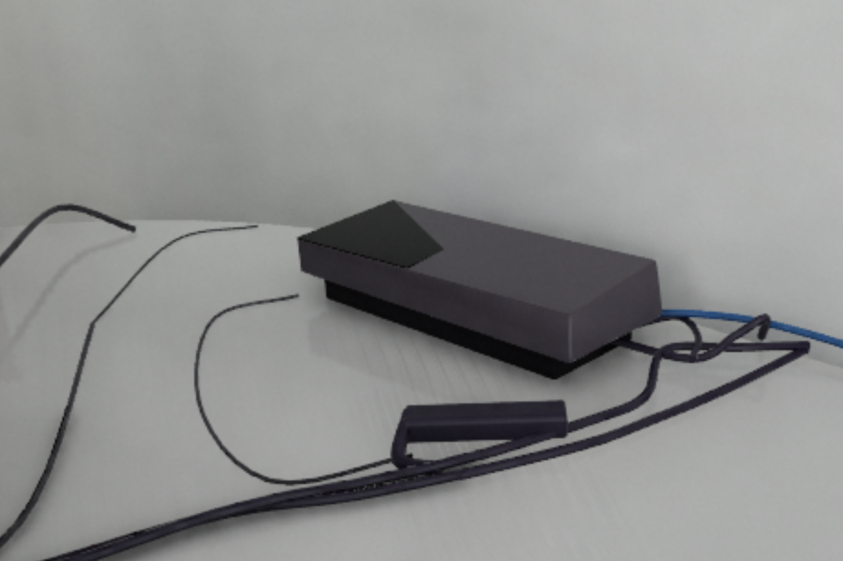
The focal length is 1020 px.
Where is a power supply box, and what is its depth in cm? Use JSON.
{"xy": [495, 286], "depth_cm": 69.0}
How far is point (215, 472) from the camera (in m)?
0.579
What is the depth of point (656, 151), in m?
0.740
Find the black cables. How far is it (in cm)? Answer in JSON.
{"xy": [389, 488], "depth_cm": 54.9}
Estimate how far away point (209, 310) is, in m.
0.789
